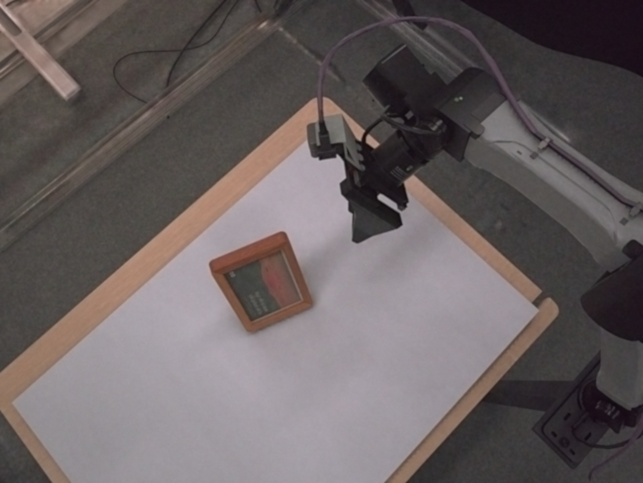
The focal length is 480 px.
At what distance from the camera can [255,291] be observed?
74.6 cm

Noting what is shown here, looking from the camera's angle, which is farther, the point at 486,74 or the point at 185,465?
the point at 185,465

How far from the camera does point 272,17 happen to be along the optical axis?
1676mm

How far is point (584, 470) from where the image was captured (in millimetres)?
1279

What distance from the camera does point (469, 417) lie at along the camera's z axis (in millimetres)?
1321

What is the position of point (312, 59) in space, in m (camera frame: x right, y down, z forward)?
(-0.032, -0.619, 1.645)

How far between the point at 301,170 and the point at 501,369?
0.494 m

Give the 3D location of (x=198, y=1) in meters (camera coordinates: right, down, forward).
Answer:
(-0.440, -0.854, 1.721)

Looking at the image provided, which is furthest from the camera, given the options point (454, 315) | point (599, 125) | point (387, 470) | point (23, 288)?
point (599, 125)

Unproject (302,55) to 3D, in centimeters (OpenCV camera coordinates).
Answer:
(-6.6, -63.5, 165.0)

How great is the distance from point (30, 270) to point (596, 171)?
1534 mm

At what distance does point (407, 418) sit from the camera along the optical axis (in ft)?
2.528

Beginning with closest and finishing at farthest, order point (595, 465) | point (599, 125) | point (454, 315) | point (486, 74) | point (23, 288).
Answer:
point (486, 74) < point (454, 315) < point (595, 465) < point (23, 288) < point (599, 125)

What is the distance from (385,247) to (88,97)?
4.215 ft

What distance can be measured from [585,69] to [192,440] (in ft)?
5.378

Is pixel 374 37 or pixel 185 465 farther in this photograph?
pixel 374 37

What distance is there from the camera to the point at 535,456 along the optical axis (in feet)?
4.235

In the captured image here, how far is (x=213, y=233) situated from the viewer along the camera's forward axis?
33.96 inches

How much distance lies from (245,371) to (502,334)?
430 millimetres

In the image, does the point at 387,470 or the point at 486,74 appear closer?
the point at 486,74

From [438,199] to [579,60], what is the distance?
3.655ft

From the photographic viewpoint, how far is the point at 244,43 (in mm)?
1649

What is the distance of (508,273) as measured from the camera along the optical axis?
2.788ft
